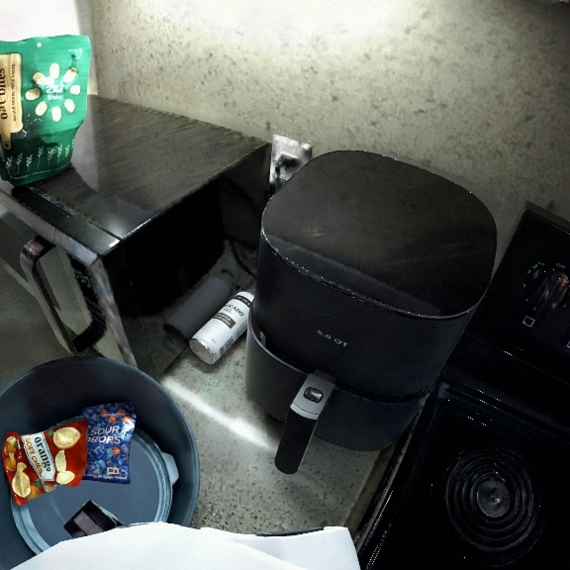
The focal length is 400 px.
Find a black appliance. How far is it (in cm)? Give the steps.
Location: (387, 234)
Edge pixels: (261, 221), (473, 314)
Size in pixels = sqrt((473 - 261)**2 + (314 - 221)**2) = 232 px
Real size ~ 22.7 cm
Depth = focal length * real size / size in pixels = 400 * 22.7 / 232 = 39.1 cm
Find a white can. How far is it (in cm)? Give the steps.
Location: (216, 341)
Edge pixels: (217, 312), (240, 334)
Size in pixels = sqrt((240 - 217)**2 + (334 - 312)**2) = 32 px
Real size ~ 5.1 cm
Depth = focal length * real size / size in pixels = 400 * 5.1 / 32 = 63.7 cm
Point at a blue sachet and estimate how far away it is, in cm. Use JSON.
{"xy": [102, 448], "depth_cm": 42.7}
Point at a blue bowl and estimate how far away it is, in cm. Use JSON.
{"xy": [51, 402], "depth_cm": 45.2}
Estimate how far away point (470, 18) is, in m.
0.367
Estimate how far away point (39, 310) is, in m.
0.640
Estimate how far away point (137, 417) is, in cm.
47.8
